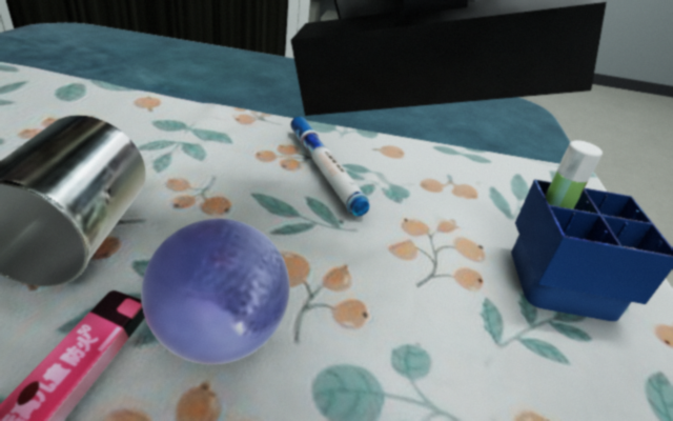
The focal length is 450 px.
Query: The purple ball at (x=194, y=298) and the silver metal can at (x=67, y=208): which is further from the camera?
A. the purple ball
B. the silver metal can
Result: B.
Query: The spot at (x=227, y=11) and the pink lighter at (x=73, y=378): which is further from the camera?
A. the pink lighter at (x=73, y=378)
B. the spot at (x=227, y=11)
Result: B.
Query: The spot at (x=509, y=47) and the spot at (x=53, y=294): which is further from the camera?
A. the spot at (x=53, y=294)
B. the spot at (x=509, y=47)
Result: A.
